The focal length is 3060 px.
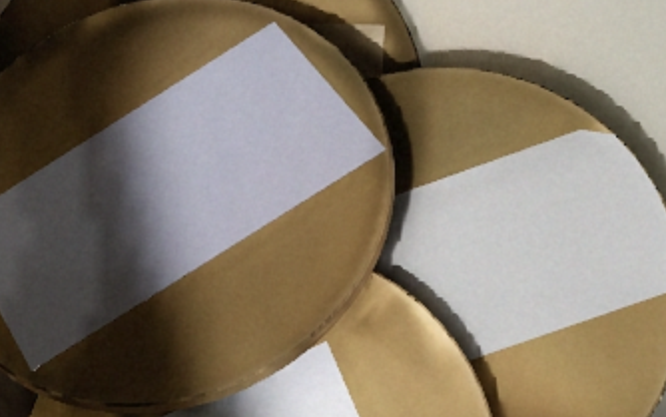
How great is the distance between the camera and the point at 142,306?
0.351 m

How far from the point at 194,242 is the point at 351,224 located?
0.061ft

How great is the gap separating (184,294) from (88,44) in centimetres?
3.8

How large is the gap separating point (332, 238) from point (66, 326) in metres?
0.032

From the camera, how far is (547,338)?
35.4 centimetres

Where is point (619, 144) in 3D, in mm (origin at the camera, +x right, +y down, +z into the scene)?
(34, -8, 361)

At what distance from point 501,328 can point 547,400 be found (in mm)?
10

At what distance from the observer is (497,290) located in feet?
1.168

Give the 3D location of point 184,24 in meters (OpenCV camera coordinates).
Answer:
(-0.018, -0.022, 0.370)

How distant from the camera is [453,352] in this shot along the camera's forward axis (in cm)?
34.9

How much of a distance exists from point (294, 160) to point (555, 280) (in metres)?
0.033

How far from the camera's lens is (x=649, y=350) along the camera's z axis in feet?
1.159

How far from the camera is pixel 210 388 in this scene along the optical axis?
1.129ft

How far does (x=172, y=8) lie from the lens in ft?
1.218

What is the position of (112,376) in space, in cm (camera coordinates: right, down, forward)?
(-2.5, 1.9, 34.7)

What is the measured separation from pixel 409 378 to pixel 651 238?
33mm

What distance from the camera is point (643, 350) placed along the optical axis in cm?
35.3

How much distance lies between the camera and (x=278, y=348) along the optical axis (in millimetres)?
345
